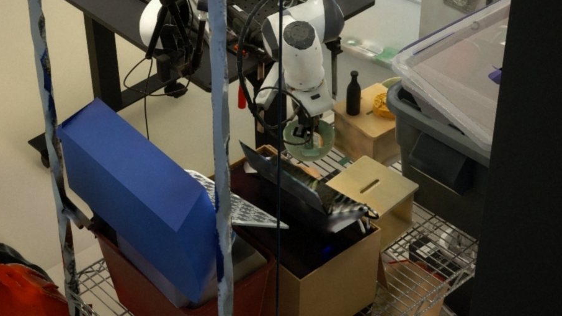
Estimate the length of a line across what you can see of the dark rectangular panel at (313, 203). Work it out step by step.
True size ≈ 8.6 cm
Edge pixels: (302, 222), (325, 184)
Apparent size = √((325 − 302)² + (222 − 184)²) = 44 px
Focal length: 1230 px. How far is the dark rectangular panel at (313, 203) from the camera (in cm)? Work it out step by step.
Distance from the camera = focal length × true size ÷ apparent size = 1230 × 8.6 ÷ 44 = 240.4 cm
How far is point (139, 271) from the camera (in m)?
2.229
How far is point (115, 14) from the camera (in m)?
3.271
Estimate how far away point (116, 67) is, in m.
3.995
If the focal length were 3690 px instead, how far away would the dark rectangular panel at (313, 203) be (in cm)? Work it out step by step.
Distance from the camera = focal length × true size ÷ apparent size = 3690 × 8.6 ÷ 44 = 721.2 cm
